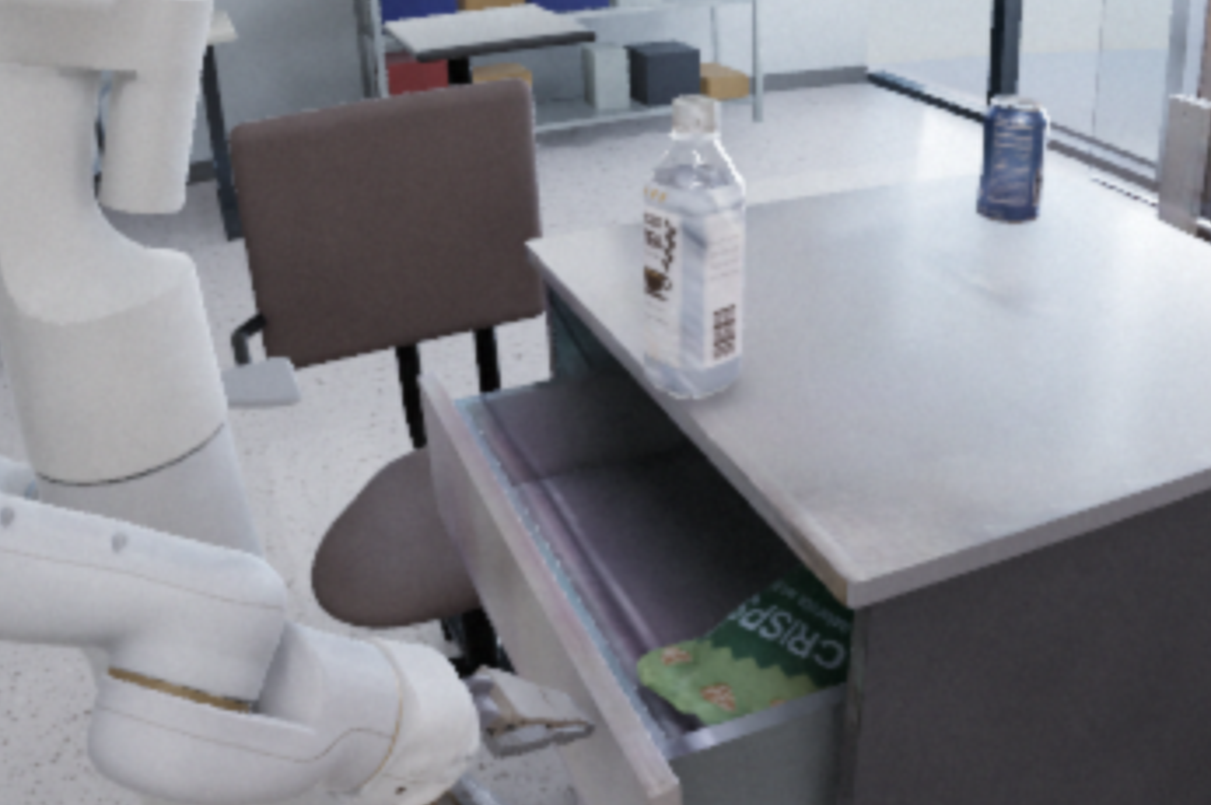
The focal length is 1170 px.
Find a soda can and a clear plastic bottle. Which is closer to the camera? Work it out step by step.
Soda can: pixel (1023, 141), depth ≈ 107.2 cm
Clear plastic bottle: pixel (687, 239), depth ≈ 74.2 cm
Compare the depths: 74.2 < 107.2
Closer to the camera: clear plastic bottle
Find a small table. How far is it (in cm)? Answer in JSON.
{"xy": [537, 22], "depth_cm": 165.2}
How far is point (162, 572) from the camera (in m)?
0.48
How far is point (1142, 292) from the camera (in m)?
0.97
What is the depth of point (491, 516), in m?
0.89
